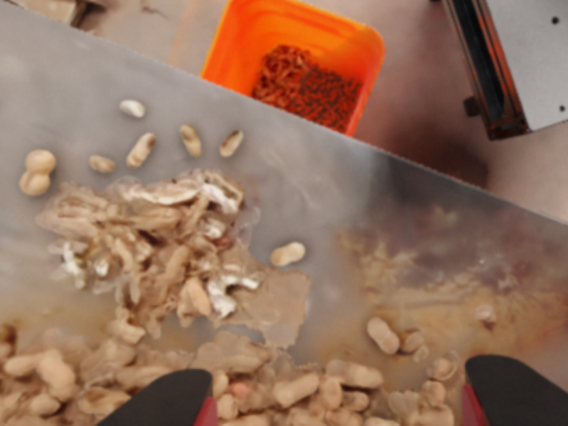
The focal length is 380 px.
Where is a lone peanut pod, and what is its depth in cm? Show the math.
Pixel: (41, 184)
Edge pixels: (31, 194), (44, 150)
Apparent span = sqrt((44 - 31)^2 + (194 - 150)^2) = 46 px
Real span: about 3.4 cm
Depth = focal length * real span / apparent span = 380 * 3.4 / 46 = 28.1 cm
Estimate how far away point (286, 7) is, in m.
0.750
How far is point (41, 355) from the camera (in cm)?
28.3
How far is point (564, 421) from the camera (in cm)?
11.7
